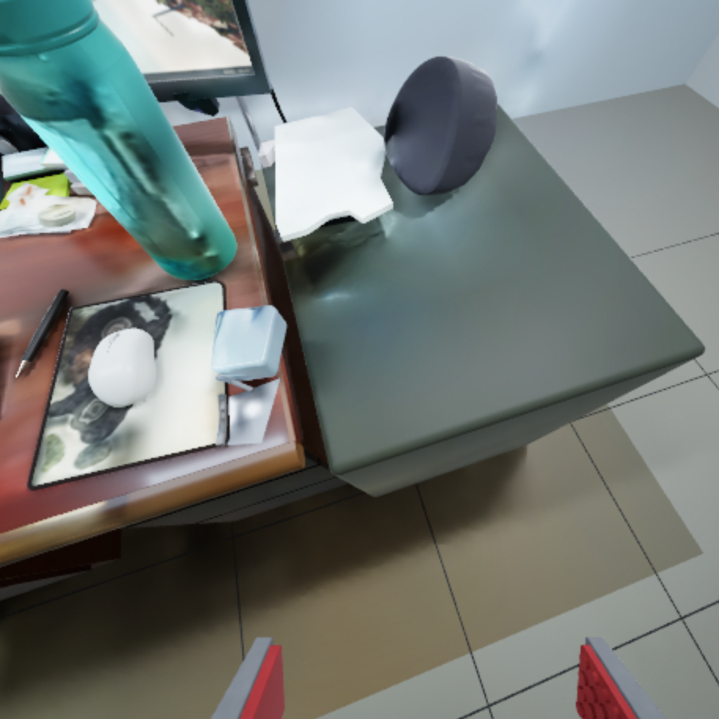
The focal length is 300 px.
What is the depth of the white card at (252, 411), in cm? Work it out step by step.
True size ≈ 4.8 cm
Endpoints: (229, 411), (270, 412)
Size in pixels = √((270 - 229)² + (412 - 411)²) = 41 px
Distance = focal length · true size / size in pixels = 300 · 4.8 / 41 = 35.1 cm
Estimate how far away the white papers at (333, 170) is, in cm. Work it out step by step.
True size ≈ 20.0 cm
Endpoints: (275, 184), (385, 158)
Size in pixels = √((385 - 275)² + (184 - 158)²) = 113 px
Distance = focal length · true size / size in pixels = 300 · 20.0 / 113 = 53.1 cm
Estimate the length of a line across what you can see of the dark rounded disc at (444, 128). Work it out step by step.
True size ≈ 20.3 cm
Endpoints: (393, 103), (488, 151)
Size in pixels = √((488 - 393)² + (151 - 103)²) = 106 px
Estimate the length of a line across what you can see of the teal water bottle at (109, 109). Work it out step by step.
True size ≈ 10.8 cm
Endpoints: (54, 152), (146, 82)
Size in pixels = √((146 - 54)² + (152 - 82)²) = 116 px
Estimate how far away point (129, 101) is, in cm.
27.4
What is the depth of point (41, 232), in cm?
46.9
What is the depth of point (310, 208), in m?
0.485
